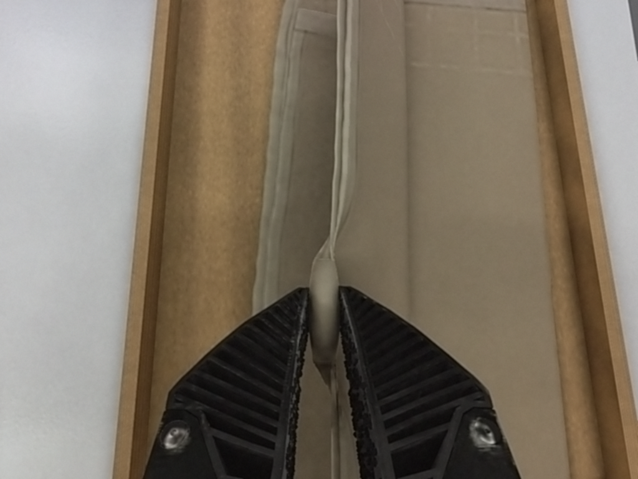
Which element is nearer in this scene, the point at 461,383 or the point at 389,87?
the point at 461,383

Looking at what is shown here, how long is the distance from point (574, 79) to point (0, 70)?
374 mm

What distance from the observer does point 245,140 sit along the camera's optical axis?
0.222 meters

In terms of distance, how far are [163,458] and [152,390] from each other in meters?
0.147

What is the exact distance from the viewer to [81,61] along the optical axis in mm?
241

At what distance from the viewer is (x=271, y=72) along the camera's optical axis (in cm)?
23.1

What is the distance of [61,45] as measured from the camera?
0.799ft

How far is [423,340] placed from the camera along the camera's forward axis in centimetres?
9.1

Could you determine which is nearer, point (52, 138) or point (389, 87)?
point (389, 87)

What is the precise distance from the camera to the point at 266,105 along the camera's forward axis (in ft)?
0.743

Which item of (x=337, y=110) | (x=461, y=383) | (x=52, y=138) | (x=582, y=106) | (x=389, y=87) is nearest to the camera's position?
(x=461, y=383)

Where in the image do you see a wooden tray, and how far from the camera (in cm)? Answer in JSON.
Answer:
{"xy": [136, 405], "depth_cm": 17.7}

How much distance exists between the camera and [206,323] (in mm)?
200

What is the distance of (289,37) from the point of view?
9.14 inches

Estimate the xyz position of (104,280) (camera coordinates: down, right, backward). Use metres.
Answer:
(0.025, -0.130, -0.213)

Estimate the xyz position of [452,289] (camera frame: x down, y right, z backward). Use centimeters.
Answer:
(2.7, 7.3, -19.1)

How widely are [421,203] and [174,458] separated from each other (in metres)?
0.171

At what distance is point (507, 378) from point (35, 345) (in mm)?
267
